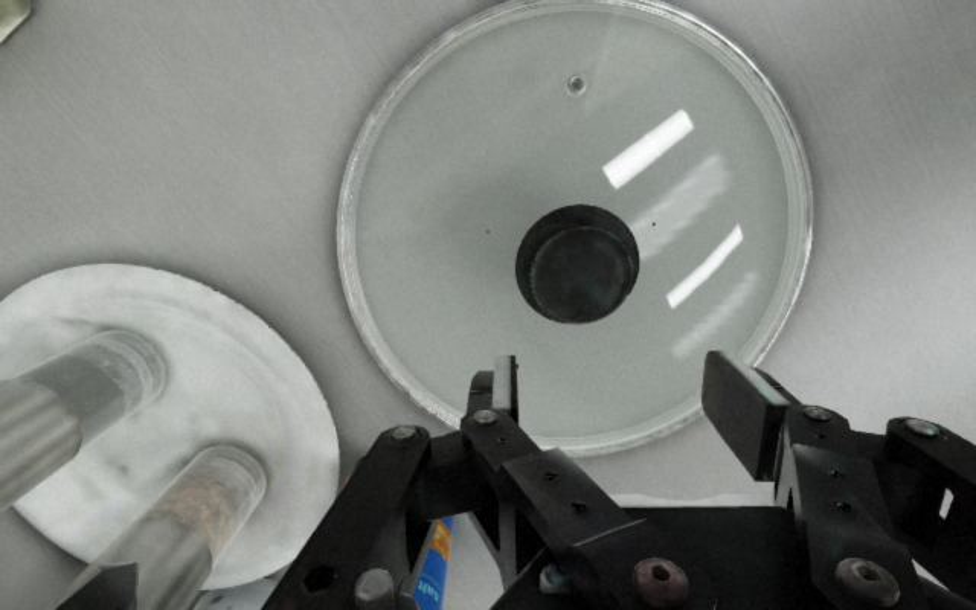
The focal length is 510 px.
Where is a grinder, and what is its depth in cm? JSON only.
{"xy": [89, 371], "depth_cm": 26.1}
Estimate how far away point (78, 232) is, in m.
0.285
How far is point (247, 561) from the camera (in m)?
0.332
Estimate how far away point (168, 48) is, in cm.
25.3
